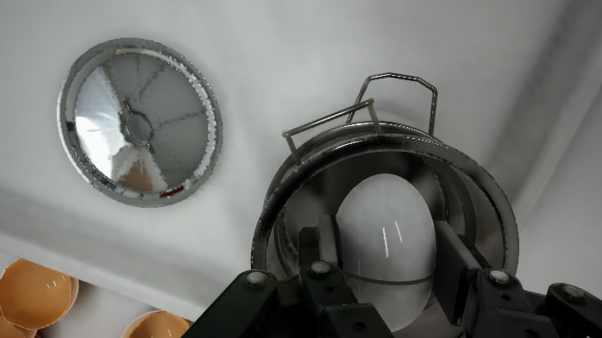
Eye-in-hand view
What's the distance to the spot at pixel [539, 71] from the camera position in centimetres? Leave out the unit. 21.9
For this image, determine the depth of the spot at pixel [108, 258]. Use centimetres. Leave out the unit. 25.9
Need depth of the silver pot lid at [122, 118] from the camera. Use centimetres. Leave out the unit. 24.7
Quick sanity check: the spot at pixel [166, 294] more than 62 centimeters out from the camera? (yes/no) No.
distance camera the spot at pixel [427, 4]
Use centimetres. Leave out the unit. 21.8
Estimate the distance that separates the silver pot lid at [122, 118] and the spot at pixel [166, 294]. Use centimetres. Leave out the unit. 10.7
